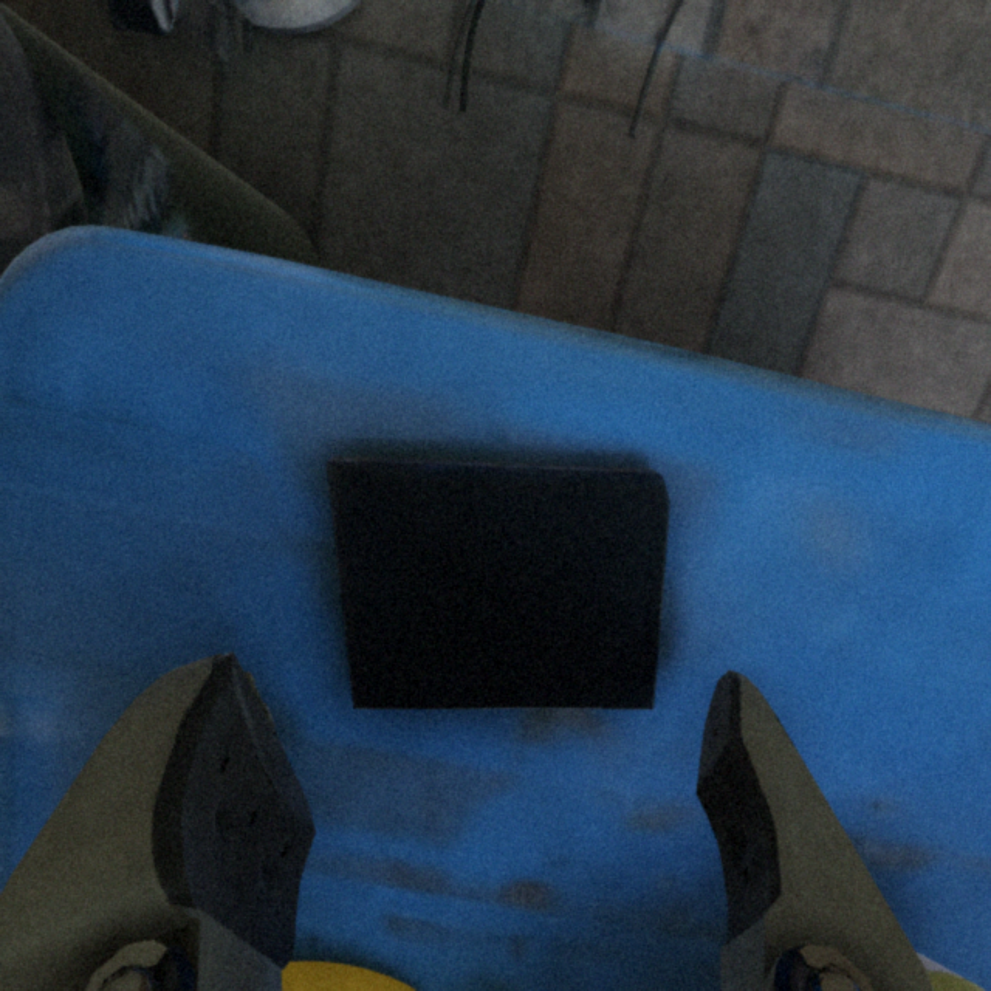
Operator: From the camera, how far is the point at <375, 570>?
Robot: 101 mm
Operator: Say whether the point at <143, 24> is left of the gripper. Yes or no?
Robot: Yes
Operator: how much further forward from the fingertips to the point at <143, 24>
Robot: 375 mm
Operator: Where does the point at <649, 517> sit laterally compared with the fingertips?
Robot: Right 29 mm
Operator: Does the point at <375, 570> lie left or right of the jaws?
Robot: Left
